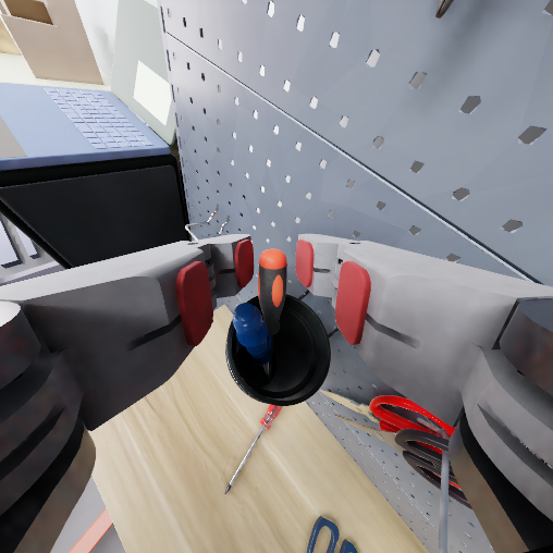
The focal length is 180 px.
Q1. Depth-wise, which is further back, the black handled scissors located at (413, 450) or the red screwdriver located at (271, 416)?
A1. the red screwdriver

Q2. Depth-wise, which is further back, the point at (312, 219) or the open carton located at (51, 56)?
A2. the open carton located at (51, 56)

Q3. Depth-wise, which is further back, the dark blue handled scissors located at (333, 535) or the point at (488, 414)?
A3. the dark blue handled scissors located at (333, 535)

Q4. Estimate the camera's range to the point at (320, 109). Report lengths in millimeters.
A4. 112 mm

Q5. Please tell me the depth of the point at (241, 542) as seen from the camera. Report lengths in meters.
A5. 0.261 m

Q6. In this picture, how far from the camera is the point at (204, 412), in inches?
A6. 12.9 in

